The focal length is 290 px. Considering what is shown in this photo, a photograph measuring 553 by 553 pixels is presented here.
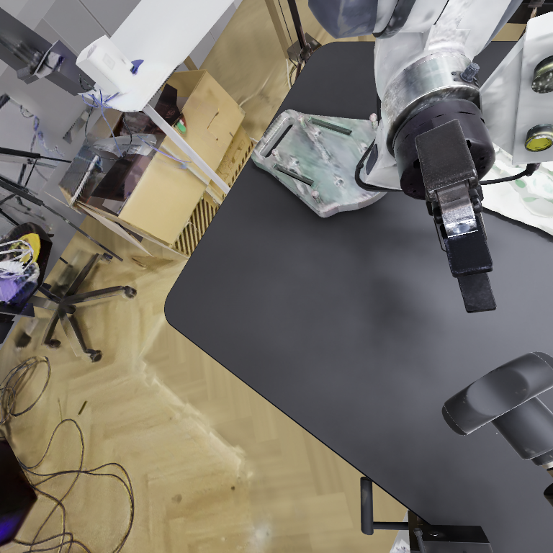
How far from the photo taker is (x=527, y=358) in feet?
0.500

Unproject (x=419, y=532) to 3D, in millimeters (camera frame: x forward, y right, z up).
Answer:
(294, 147, -263)

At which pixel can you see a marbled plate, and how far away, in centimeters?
[312, 158], 51.8 centimeters

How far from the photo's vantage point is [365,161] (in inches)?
18.66

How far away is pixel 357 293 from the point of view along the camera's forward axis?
0.433 m

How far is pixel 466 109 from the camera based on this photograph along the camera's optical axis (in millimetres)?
236

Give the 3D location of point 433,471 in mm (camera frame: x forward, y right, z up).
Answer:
(336, 184, -229)

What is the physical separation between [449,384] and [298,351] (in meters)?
0.201

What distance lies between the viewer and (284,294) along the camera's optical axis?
479 mm

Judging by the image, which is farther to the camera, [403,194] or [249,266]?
[249,266]

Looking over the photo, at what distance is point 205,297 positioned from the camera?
538 mm

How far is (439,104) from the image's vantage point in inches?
9.51

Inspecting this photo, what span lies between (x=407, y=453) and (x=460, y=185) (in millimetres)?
329

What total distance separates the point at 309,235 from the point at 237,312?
0.603 feet

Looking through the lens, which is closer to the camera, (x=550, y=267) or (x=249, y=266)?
(x=550, y=267)

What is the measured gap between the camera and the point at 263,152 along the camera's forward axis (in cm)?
58.1

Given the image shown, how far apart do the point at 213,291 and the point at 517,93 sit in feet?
1.543
